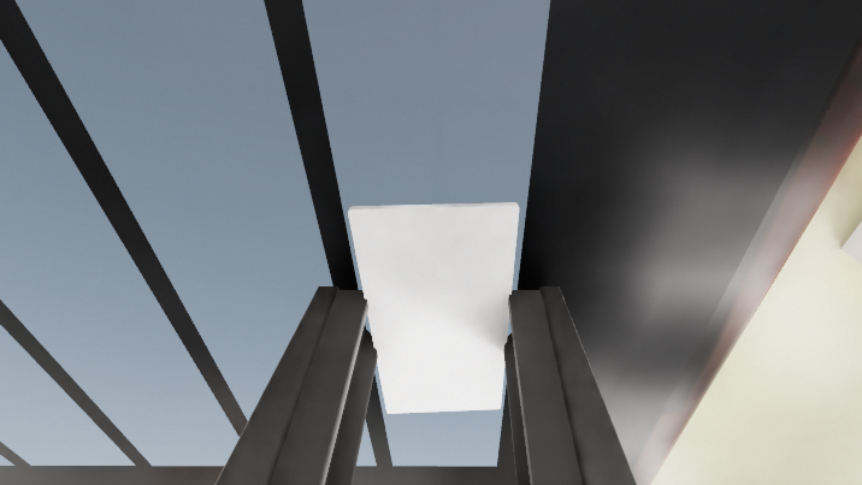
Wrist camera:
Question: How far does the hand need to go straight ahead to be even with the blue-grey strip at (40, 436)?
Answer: That'd be 0.005 m.

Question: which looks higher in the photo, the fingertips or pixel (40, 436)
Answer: In the photo, the fingertips appear higher than pixel (40, 436).

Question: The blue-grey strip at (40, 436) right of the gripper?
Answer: no

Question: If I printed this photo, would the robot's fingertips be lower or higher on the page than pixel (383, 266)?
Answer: In the photo, the robot's fingertips appear lower than pixel (383, 266).

